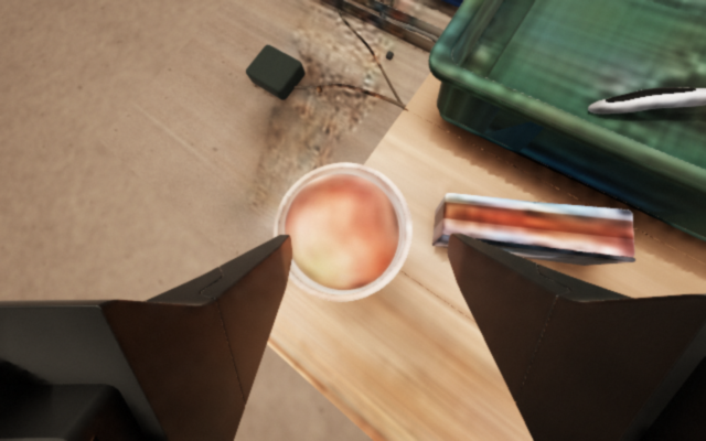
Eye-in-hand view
I want to know how far the striped rectangular block seen at (598, 243) is from the camera. Roughly is fine.

20 cm.

I want to know how far the dark rectangular block seen at (273, 67) is from the camera. Roughly is fine.

84 cm.

I want to know how far point (473, 216) is from the camera. Roughly is fine.

21 cm.

I want to know how far point (500, 77) is from the camera. Roughly is fine.

27 cm.

I want to know how far point (586, 15) is from the camera. Roughly is fine.

28 cm.

